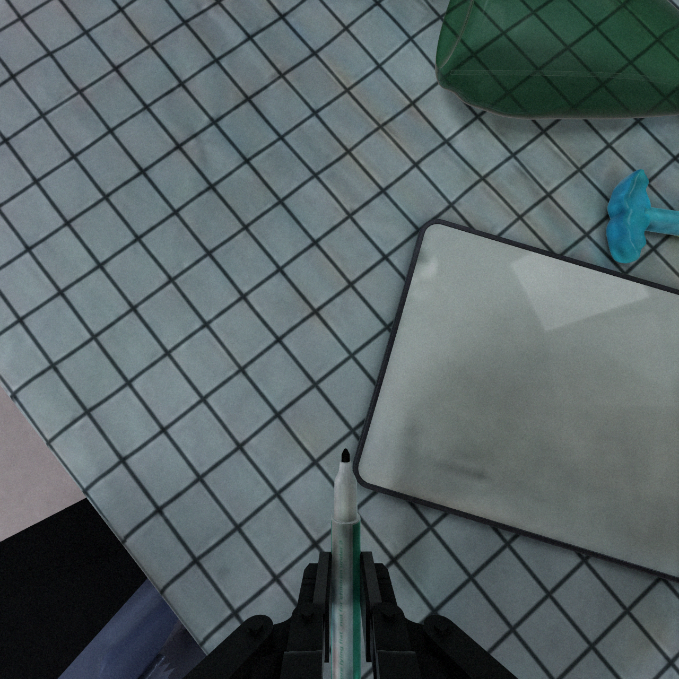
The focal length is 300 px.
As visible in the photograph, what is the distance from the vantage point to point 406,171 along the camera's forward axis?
26.0 centimetres

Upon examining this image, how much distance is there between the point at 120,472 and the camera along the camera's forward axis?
229 millimetres

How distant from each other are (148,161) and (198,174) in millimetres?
44

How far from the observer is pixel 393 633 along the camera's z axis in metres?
0.105

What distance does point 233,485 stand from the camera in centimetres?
22.9

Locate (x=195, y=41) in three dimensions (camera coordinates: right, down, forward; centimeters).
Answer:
(-13.0, -27.0, 26.9)

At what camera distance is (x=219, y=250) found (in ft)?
0.816

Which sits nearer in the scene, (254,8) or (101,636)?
(254,8)

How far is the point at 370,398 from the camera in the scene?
0.783 feet

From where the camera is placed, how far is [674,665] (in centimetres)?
22.3

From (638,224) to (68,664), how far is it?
64.2 cm

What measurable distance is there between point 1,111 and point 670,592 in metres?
0.674

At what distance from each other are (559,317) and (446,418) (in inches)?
4.92

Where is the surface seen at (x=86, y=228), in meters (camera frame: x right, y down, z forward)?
(-0.211, -0.093, 0.248)

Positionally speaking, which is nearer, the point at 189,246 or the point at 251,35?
the point at 189,246

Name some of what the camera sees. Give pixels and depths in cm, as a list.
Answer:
- marker (341, 541): 14.8 cm

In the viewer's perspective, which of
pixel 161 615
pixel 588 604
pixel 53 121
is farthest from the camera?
pixel 161 615

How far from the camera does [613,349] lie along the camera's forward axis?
0.788 feet
